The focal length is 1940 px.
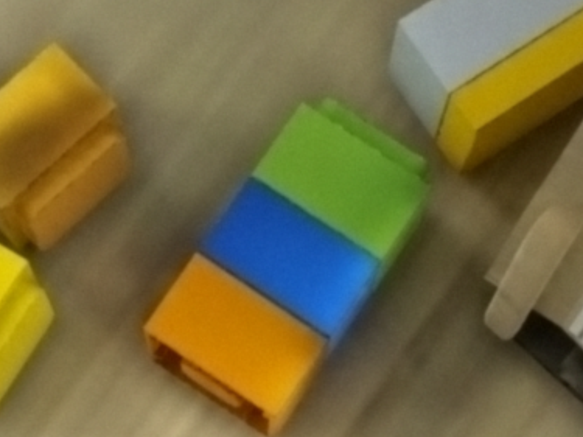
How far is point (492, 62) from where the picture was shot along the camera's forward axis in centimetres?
40.2

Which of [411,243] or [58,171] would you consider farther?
[411,243]

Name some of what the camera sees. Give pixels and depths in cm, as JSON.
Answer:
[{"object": "orange-yellow brick", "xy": [41, 165], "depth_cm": 39.4}, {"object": "grey-yellow toy block", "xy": [518, 62], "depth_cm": 40.2}]

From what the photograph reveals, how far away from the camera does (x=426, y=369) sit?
417 millimetres

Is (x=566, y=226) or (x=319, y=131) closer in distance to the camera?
(x=566, y=226)

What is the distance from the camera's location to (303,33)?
43.7 centimetres

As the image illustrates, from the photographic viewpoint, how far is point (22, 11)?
43.6 centimetres

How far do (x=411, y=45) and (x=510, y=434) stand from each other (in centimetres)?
8.6

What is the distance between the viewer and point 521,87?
1.315 feet

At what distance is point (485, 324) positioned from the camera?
0.420 metres

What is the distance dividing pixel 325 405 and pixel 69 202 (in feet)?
0.227

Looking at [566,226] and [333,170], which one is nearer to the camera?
[566,226]

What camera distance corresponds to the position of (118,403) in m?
0.414

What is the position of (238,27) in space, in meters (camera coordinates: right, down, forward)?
(-0.012, -0.043, 0.437)

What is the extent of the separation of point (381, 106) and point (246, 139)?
1.22 inches

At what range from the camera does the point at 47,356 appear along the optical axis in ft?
1.365

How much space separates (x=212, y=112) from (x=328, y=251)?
0.056 meters

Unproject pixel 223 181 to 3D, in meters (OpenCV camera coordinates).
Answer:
(-0.015, -0.008, 0.427)
